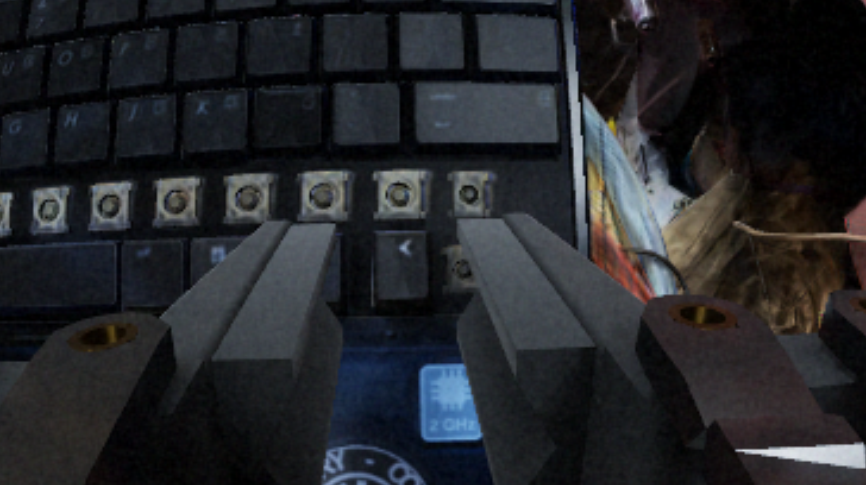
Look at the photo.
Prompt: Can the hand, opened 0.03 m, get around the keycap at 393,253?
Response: yep

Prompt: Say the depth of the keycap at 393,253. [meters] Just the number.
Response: 0.147

